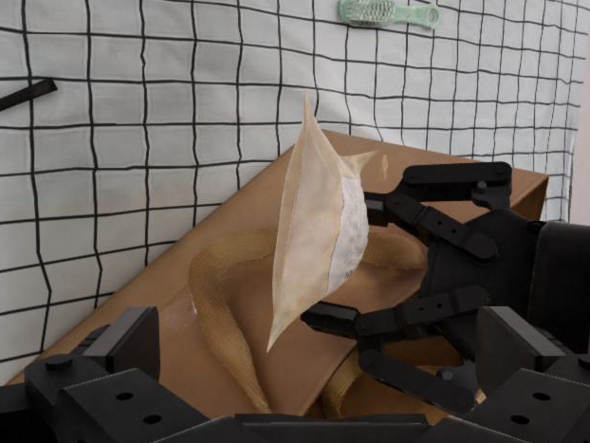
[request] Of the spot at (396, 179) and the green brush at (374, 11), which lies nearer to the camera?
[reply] The spot at (396, 179)
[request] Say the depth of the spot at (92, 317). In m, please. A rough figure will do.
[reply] 0.51 m
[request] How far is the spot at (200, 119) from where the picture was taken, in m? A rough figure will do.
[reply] 0.55 m
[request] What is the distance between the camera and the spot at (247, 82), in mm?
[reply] 570 mm
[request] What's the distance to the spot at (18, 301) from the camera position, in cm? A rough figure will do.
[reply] 48 cm
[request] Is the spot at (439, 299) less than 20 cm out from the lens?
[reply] No
